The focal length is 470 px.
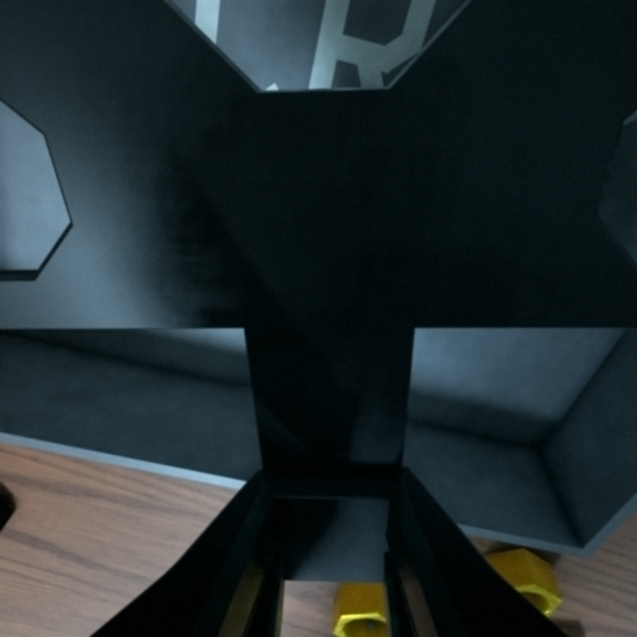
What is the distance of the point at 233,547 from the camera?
0.061 m

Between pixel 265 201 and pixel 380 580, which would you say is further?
pixel 380 580

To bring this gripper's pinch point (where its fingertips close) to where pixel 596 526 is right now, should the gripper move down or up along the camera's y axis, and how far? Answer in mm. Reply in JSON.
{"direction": "down", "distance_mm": 22}

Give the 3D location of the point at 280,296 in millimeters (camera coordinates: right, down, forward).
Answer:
(-5, -3, 63)

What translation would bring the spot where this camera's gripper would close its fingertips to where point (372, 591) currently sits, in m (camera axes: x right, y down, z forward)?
(0.022, 0.092, 0.123)

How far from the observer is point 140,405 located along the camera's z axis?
13.7 cm

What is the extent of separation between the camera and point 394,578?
0.261ft

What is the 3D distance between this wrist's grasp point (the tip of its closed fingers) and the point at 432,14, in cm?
9.9

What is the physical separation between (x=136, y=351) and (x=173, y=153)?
108mm

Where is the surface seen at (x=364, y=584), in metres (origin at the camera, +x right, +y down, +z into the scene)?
(0.022, 0.125, 0.220)

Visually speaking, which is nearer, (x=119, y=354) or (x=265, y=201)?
(x=265, y=201)

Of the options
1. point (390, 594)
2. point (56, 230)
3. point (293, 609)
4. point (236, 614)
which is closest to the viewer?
point (236, 614)

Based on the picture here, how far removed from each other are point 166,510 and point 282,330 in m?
0.172

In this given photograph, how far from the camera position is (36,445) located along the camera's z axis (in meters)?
0.122

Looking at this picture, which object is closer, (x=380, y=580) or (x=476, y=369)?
(x=380, y=580)

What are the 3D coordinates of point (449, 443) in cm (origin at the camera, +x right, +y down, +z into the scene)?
(4.3, 4.1, 15.4)

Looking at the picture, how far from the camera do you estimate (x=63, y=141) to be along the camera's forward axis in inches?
2.11

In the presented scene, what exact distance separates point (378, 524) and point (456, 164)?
2.29 inches

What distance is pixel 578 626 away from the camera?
0.771 feet

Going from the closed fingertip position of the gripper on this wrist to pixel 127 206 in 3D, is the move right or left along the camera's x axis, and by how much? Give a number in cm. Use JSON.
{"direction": "left", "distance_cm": 2.6}

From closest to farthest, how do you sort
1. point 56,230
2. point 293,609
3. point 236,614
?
point 236,614, point 56,230, point 293,609

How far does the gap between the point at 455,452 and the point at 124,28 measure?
0.142 m

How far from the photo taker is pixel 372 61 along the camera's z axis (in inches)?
4.00

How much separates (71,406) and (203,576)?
0.307 feet

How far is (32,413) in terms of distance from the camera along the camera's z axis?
0.126 meters

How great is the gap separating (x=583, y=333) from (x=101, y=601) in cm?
27.0

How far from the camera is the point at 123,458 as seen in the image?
0.122 metres
